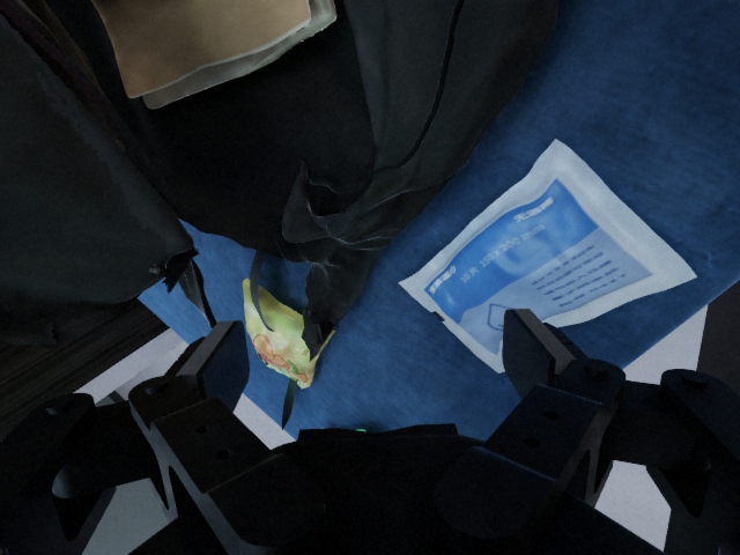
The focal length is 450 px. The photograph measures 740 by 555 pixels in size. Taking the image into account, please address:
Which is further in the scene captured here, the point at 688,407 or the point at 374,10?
the point at 374,10

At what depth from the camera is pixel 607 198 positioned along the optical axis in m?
0.187

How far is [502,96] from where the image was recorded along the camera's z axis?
6.78 inches

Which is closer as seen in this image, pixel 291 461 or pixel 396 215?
pixel 291 461

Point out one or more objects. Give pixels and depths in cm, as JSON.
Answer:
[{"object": "yellow snack bag", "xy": [293, 353], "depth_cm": 39.1}]

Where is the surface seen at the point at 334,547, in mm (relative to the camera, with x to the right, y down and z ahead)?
(-5, 37, 61)

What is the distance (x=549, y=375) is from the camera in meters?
0.111

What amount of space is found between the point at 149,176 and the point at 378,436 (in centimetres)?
16.0

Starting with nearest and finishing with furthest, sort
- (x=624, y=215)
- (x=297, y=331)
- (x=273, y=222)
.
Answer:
(x=624, y=215)
(x=273, y=222)
(x=297, y=331)

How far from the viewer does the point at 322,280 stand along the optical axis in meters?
0.315

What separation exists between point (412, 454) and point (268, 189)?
273mm

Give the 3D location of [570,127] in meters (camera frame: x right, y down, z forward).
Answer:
(0.083, -0.062, 0.184)

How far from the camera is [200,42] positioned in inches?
10.22

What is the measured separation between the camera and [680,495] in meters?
0.091

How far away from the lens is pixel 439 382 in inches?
12.76

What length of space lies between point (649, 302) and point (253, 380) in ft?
1.455

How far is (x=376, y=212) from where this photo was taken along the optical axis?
22.7cm

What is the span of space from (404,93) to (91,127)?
0.395ft
